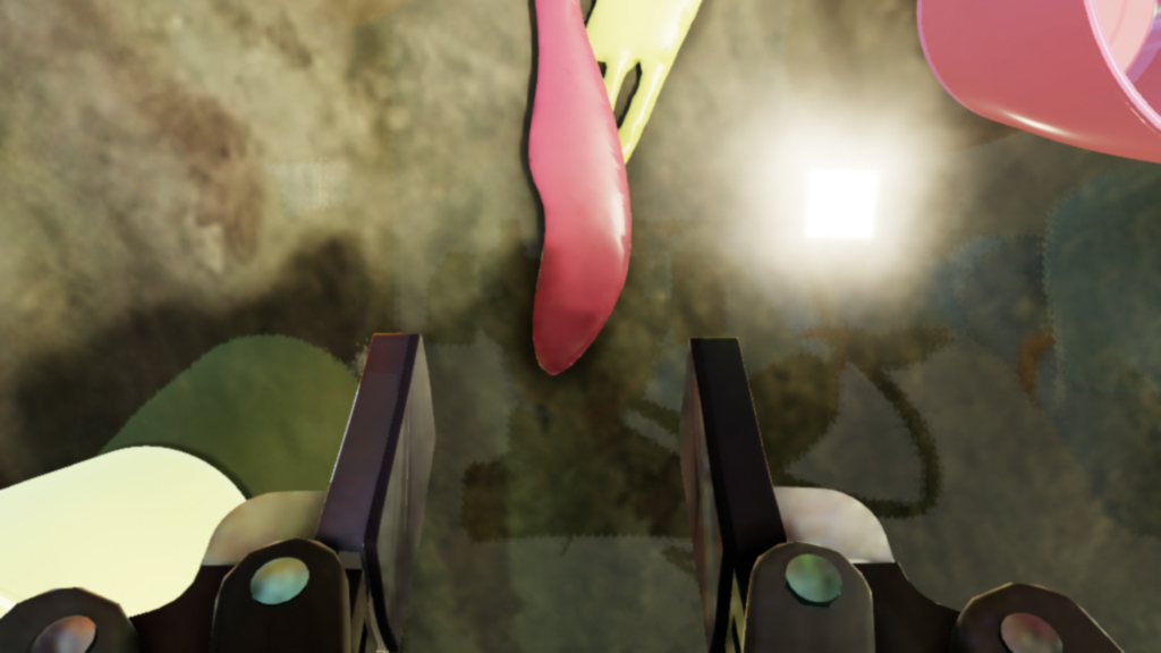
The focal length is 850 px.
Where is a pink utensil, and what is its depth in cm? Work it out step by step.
Position in the image: (581, 219)
Edge pixels: (537, 187), (627, 185)
Size in the image = √((627 − 537)² + (187 − 185)²) = 90 px
True size ≈ 2.1 cm
Distance = focal length × true size / size in the image = 850 × 2.1 / 90 = 19.8 cm
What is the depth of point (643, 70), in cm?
19.6
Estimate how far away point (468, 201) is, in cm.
20.6
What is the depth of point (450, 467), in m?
0.221
